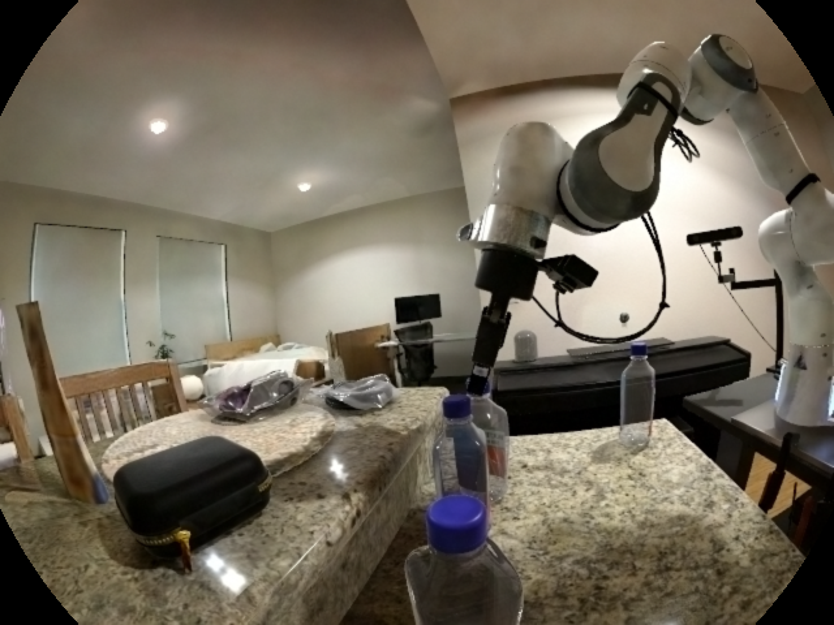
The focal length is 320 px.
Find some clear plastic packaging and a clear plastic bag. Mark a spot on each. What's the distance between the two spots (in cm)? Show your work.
Clear plastic packaging: pixel (382, 388), depth ≈ 54.2 cm
Clear plastic bag: pixel (258, 400), depth ≈ 47.2 cm
Offset in the image plane ≈ 20.5 cm
Depth offset = 54.2 - 47.2 = 7.0 cm
Distance = sqrt(offset in the image plane^2 + depth offset^2) = sqrt(20.5^2 + 7.0^2) = 21.7 cm
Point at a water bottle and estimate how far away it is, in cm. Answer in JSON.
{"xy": [636, 393], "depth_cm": 42.3}
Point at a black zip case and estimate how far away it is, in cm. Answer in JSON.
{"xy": [209, 474], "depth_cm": 17.9}
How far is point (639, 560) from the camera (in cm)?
19.6
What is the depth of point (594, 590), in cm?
18.1
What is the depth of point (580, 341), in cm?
159.1
